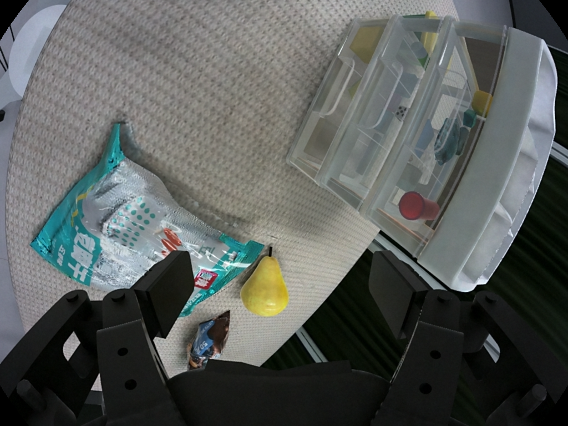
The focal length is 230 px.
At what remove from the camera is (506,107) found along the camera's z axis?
0.09 m

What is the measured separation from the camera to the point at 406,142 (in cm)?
15.5

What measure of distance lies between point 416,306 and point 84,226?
22.9cm

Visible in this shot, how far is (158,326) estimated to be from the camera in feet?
0.22

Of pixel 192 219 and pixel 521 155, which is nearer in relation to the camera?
pixel 521 155

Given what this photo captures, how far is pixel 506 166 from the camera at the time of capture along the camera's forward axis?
0.09 m

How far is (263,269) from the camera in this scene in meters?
0.31

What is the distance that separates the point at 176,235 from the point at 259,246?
100 mm

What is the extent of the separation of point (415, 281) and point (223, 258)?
8.41 inches

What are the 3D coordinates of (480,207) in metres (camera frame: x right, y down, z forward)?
(0.122, -0.004, 0.106)

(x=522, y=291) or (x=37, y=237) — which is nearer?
(x=37, y=237)

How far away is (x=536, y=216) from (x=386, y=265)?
0.63 metres

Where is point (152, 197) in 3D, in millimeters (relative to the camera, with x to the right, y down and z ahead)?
(-118, -14, 182)

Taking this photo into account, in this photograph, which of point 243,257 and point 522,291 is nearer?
point 243,257

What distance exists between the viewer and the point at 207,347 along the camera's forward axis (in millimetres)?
297

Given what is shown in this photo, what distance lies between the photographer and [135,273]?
20.8 cm

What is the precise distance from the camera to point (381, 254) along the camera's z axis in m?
0.09
